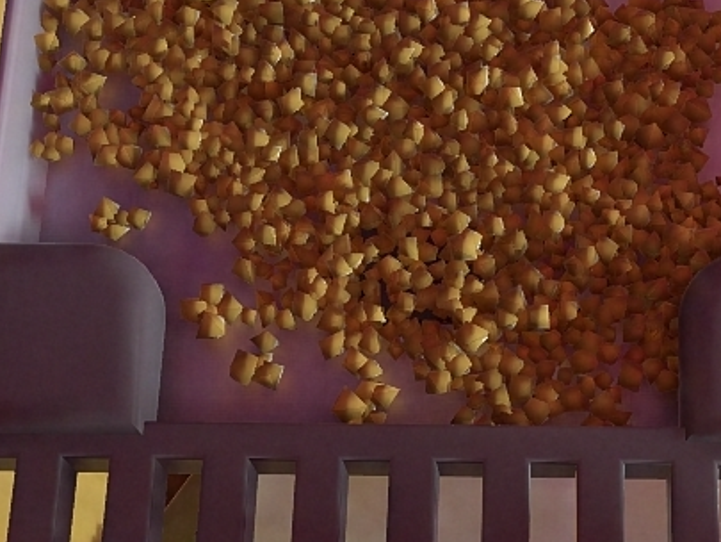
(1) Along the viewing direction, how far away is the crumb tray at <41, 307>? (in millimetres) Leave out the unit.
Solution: 108
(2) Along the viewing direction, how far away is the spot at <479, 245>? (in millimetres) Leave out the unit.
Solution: 110
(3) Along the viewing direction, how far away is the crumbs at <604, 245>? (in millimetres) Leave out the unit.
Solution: 107
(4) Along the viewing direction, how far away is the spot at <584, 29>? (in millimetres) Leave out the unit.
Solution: 114
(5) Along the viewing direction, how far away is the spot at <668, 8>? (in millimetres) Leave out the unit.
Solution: 116
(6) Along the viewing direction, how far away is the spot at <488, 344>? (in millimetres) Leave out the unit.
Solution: 107
